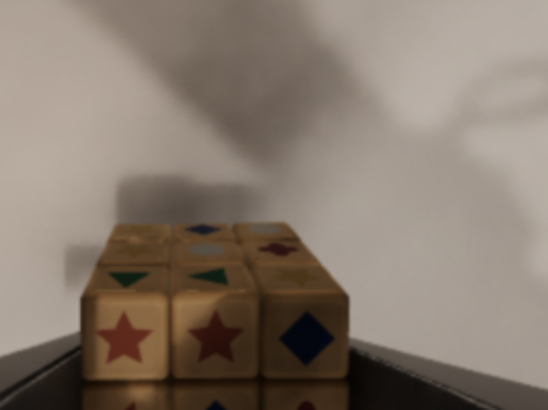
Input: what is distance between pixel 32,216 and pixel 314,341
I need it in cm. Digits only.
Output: 12.9
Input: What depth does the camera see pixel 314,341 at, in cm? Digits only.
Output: 11.3
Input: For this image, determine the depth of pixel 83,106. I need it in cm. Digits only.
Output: 17.7
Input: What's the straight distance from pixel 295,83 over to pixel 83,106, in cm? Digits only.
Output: 8.4
